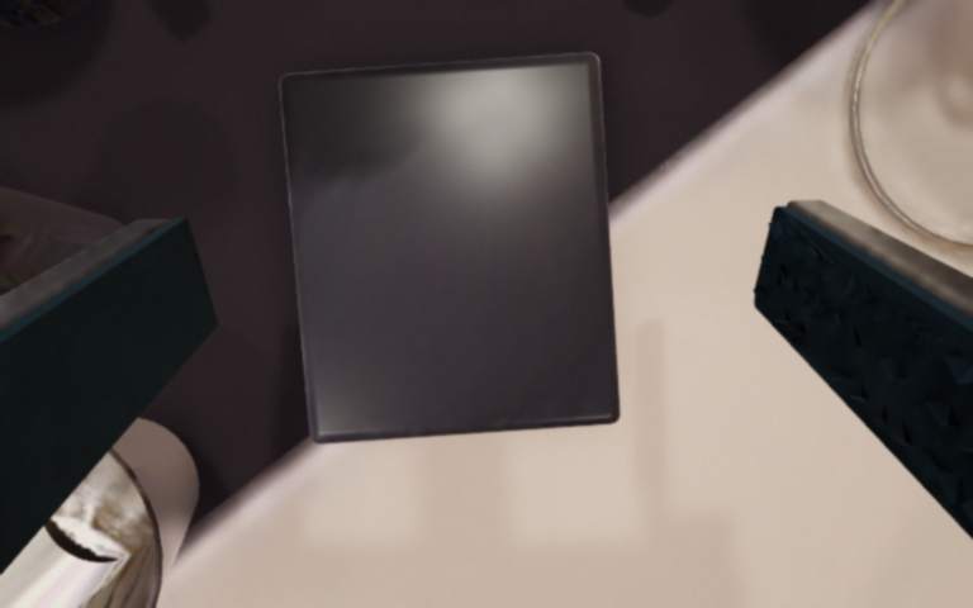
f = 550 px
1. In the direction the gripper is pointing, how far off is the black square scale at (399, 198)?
5.9 cm ahead.
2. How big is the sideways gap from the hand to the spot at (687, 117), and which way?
6.2 cm to the right.
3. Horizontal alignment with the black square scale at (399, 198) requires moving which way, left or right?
Left, that's it.
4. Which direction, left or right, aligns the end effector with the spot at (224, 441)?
The answer is left.
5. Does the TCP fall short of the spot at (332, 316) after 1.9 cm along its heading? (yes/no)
Yes
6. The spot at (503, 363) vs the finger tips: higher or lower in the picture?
The spot at (503, 363) is lower in the picture.
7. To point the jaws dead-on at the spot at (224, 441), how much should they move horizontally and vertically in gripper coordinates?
The gripper should go 7.9 cm to the left and 7.8 cm down.
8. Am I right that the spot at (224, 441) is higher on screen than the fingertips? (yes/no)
No.
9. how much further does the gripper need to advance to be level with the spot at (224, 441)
Looks like 4.5 cm.
